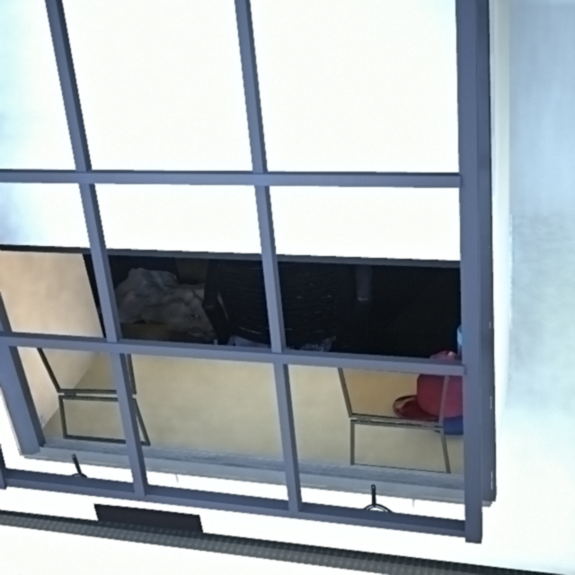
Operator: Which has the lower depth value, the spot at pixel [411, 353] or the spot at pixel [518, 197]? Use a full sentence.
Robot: When the spot at pixel [411, 353] and the spot at pixel [518, 197] are compared by distance to the camera, the closer is the spot at pixel [518, 197].
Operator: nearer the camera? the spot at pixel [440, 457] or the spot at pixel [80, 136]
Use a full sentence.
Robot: Comparing the spot at pixel [440, 457] and the spot at pixel [80, 136], the smaller distance from the camera belongs to the spot at pixel [80, 136].
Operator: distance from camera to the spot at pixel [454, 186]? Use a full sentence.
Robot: The scene depth at the spot at pixel [454, 186] is 6.1 feet.
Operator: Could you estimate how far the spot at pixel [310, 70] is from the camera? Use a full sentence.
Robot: The image puts the spot at pixel [310, 70] at a depth of 6.8 feet.
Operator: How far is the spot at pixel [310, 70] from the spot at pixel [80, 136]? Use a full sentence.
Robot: The vector from the spot at pixel [310, 70] to the spot at pixel [80, 136] has a length of 1.6 feet.
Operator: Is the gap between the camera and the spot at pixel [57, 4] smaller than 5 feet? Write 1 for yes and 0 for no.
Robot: 0
